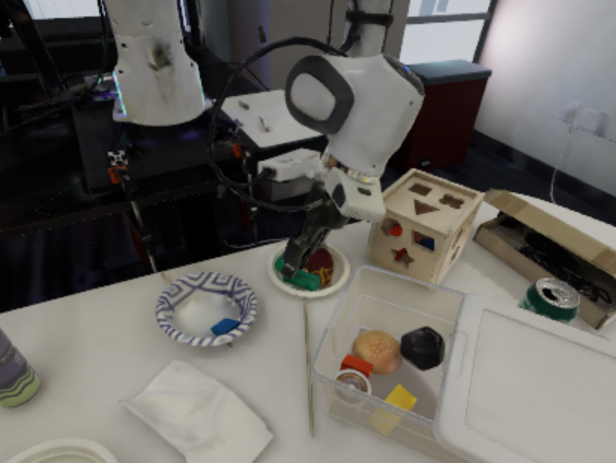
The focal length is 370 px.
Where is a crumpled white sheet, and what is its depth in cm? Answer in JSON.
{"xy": [220, 442], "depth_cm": 43.7}
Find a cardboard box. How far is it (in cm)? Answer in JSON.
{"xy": [574, 238], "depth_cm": 60.4}
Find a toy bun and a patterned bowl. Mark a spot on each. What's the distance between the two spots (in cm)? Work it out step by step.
Toy bun: pixel (376, 351), depth: about 53.2 cm
Patterned bowl: pixel (187, 305), depth: about 59.9 cm
Gap in the image plane: about 29.9 cm
Depth gap = 59.9 - 53.2 = 6.7 cm
Straight-line distance = sqrt(gap in the image plane^2 + depth gap^2) = sqrt(29.9^2 + 6.7^2) = 30.6 cm
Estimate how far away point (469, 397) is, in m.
0.375
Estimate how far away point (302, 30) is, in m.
1.543
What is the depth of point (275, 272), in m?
0.662
